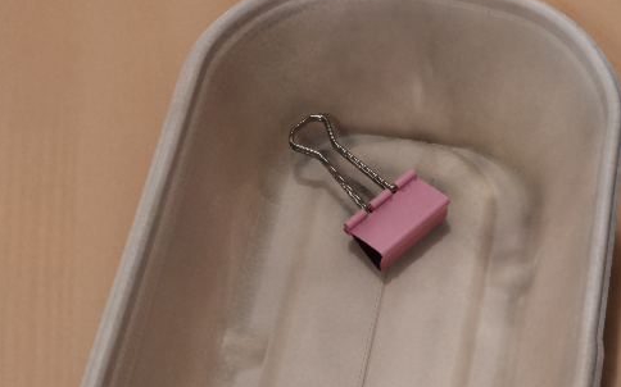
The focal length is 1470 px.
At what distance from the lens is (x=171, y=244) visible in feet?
1.20

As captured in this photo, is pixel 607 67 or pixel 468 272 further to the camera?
pixel 468 272

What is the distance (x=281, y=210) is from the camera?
417mm

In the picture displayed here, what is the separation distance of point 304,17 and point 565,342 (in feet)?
0.38

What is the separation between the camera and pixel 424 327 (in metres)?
0.39

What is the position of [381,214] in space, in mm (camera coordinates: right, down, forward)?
(19, 6, 402)

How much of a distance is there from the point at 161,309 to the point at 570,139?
117 millimetres

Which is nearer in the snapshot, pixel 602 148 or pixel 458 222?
pixel 602 148

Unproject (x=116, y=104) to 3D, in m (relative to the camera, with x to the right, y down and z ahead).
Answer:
(-0.058, -0.027, 0.442)

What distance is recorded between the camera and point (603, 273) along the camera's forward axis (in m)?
0.34

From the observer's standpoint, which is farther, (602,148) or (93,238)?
(93,238)

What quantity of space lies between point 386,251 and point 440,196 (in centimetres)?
2.2

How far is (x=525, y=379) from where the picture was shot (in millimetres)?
369

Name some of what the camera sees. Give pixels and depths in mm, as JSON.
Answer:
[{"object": "pink binder clip", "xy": [388, 215], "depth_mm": 401}]

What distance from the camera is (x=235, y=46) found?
391mm

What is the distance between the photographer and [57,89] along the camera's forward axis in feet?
1.47

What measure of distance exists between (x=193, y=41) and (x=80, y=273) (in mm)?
84

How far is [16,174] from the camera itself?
0.43 meters
